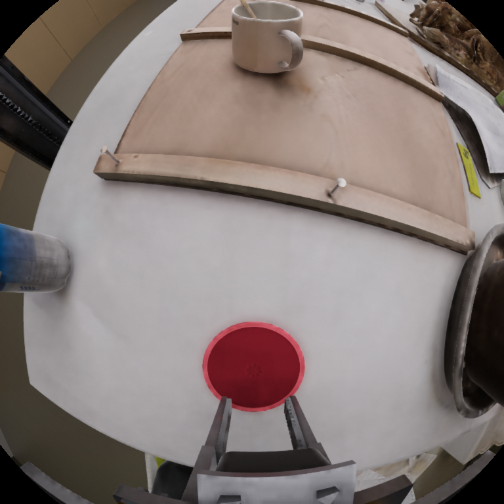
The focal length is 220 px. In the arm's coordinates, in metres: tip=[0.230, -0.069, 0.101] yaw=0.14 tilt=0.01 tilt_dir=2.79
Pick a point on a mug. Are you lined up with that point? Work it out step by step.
Mug: at (270, 46)
Going straight down, the gripper lands at: (257, 375)
Gap right in the image ~ 0.017 m
Gap up in the image ~ 0.334 m
Image right, in the arm's axes = (cos(yaw), sin(yaw)) = (cos(0.14), sin(0.14)) = (0.990, 0.140)
Image up, in the arm's axes = (-sin(yaw), cos(yaw)) = (-0.140, 0.990)
Move = gap right * image right + gap up * image up = 0.017 * (0.990, 0.140) + 0.334 * (-0.140, 0.990) = (-0.030, 0.333) m
Goal = tip + move = (0.230, -0.069) + (-0.030, 0.333) = (0.200, 0.264) m
Distance to move = sqrt((-0.030)**2 + 0.333**2) = 0.334 m
Lined up (within 0.02 m)? 0.334 >= 0.02, so no
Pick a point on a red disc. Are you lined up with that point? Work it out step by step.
Red disc: at (271, 368)
Going straight down, the gripper lands at: (257, 375)
Gap right in the image ~ 0.012 m
Gap up in the image ~ 0.006 m
Image right, in the arm's axes = (cos(yaw), sin(yaw)) = (cos(0.14), sin(0.14)) = (0.990, 0.140)
Image up, in the arm's axes = (-sin(yaw), cos(yaw)) = (-0.140, 0.990)
Move = gap right * image right + gap up * image up = 0.012 * (0.990, 0.140) + 0.006 * (-0.140, 0.990) = (0.011, 0.008) m
Goal = tip + move = (0.230, -0.069) + (0.011, 0.008) = (0.241, -0.061) m
Distance to move = sqrt(0.011**2 + 0.008**2) = 0.014 m
Lined up (within 0.02 m)? 0.014 < 0.02, so yes
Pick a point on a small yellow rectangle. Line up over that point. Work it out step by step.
Small yellow rectangle: at (467, 161)
Going straight down, the gripper lands at: (257, 375)
Gap right in the image ~ 0.330 m
Gap up in the image ~ 0.249 m
Image right, in the arm's axes = (cos(yaw), sin(yaw)) = (cos(0.14), sin(0.14)) = (0.990, 0.140)
Image up, in the arm's axes = (-sin(yaw), cos(yaw)) = (-0.140, 0.990)
Move = gap right * image right + gap up * image up = 0.330 * (0.990, 0.140) + 0.249 * (-0.140, 0.990) = (0.292, 0.293) m
Goal = tip + move = (0.230, -0.069) + (0.292, 0.293) = (0.522, 0.224) m
Distance to move = sqrt(0.292**2 + 0.293**2) = 0.414 m
Lined up to begin with (within 0.02 m)? 0.414 >= 0.02, so no
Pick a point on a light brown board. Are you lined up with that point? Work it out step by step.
Light brown board: at (314, 121)
Going straight down, the gripper lands at: (257, 375)
Gap right in the image ~ 0.063 m
Gap up in the image ~ 0.252 m
Image right, in the arm's axes = (cos(yaw), sin(yaw)) = (cos(0.14), sin(0.14)) = (0.990, 0.140)
Image up, in the arm's axes = (-sin(yaw), cos(yaw)) = (-0.140, 0.990)
Move = gap right * image right + gap up * image up = 0.063 * (0.990, 0.140) + 0.252 * (-0.140, 0.990) = (0.027, 0.258) m
Goal = tip + move = (0.230, -0.069) + (0.027, 0.258) = (0.257, 0.189) m
Distance to move = sqrt(0.027**2 + 0.258**2) = 0.259 m
Lined up (within 0.02 m)? 0.259 >= 0.02, so no
